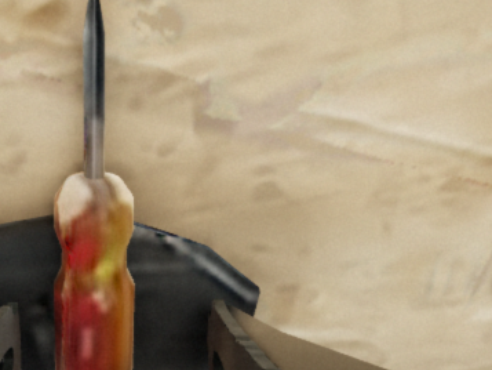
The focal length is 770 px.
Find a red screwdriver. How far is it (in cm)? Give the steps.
Location: (97, 297)
Endpoints: (55, 202), (133, 202)
Size in pixels = 133 − 55 = 78 px
True size ≈ 1.7 cm
Distance = focal length × true size ÷ size in pixels = 770 × 1.7 ÷ 78 = 16.8 cm
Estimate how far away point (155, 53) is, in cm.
16.6
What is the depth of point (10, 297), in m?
0.183
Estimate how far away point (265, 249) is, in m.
0.184
